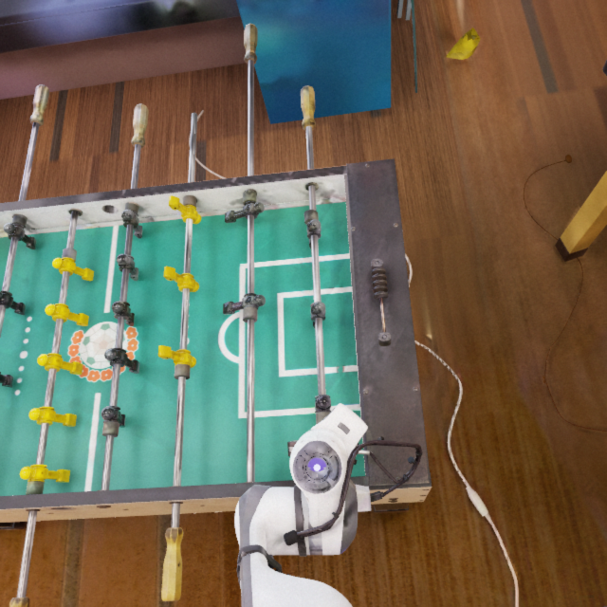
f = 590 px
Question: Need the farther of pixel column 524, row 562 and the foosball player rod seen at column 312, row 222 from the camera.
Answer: pixel column 524, row 562

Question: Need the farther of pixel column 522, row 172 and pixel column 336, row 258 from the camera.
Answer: pixel column 522, row 172

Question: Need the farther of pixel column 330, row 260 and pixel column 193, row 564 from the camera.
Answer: pixel column 193, row 564

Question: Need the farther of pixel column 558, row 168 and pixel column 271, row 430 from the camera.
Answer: pixel column 558, row 168

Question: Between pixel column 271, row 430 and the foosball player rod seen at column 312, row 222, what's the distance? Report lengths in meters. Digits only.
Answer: 0.47

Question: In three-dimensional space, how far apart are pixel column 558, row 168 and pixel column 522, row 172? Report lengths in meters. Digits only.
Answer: 0.13

